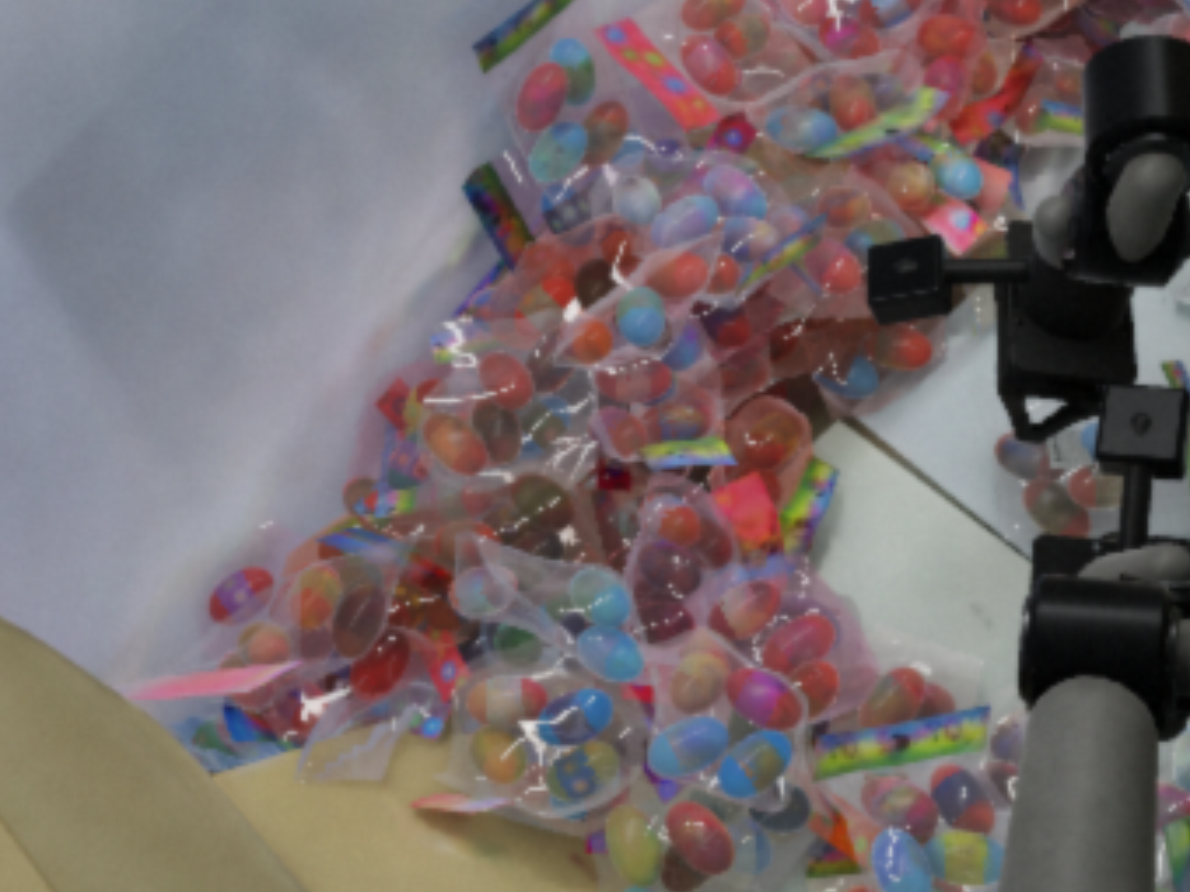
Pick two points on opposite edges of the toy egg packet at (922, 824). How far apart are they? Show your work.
Physical span ≈ 8.4 cm
Edges: (850, 836), (1004, 811)
Span in pixels = sqrt((1004 - 850)^2 + (836 - 811)^2) = 156 px
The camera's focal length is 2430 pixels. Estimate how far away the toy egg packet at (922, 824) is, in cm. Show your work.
Depth = focal length * physical span / span in pixels = 2430 * 8.4 / 156 = 130.8 cm
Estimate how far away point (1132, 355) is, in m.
1.277
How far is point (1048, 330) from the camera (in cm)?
128.2
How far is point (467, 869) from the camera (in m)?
1.323
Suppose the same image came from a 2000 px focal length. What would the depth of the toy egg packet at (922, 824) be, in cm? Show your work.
Depth = focal length * physical span / span in pixels = 2000 * 8.4 / 156 = 107.7 cm
